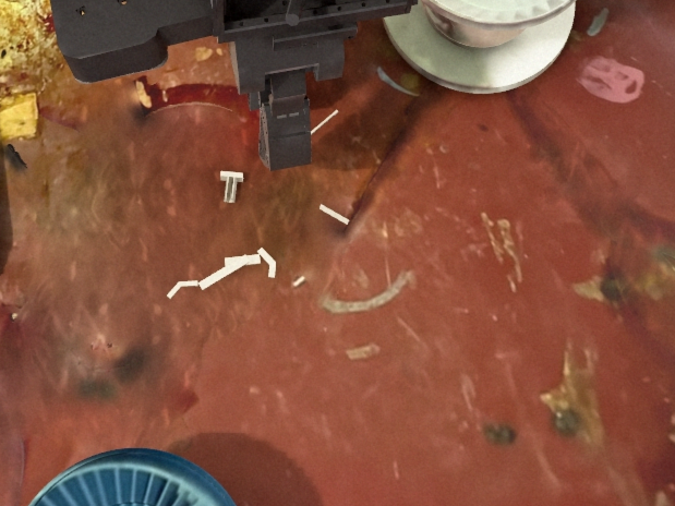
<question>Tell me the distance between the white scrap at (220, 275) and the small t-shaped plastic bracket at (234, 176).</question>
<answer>Best guess: 2.6 in.</answer>
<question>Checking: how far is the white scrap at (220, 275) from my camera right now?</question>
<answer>Its depth is about 34.9 in.</answer>
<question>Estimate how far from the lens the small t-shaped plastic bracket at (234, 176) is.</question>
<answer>Its depth is about 35.6 in.</answer>
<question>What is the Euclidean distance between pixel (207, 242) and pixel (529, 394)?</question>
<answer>It comes to 8.9 in.</answer>
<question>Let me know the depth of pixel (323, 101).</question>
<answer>Pixel (323, 101) sits about 36.7 in away.</answer>
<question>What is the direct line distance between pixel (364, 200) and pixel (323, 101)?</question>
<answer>roughly 3.0 in</answer>
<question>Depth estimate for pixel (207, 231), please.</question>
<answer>Around 35.4 in.</answer>
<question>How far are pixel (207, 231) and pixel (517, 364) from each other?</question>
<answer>Looks like 8.5 in.</answer>
